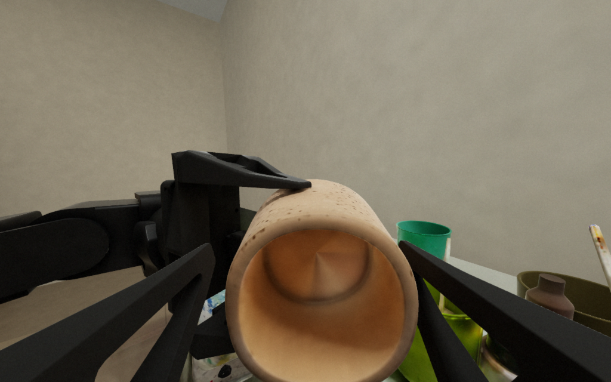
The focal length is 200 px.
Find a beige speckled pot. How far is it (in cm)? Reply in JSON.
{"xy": [284, 273], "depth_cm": 14.2}
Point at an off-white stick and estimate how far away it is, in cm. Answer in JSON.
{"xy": [600, 249], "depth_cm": 16.2}
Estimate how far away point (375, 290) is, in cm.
11.6
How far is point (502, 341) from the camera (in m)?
0.06
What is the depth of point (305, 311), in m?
0.13
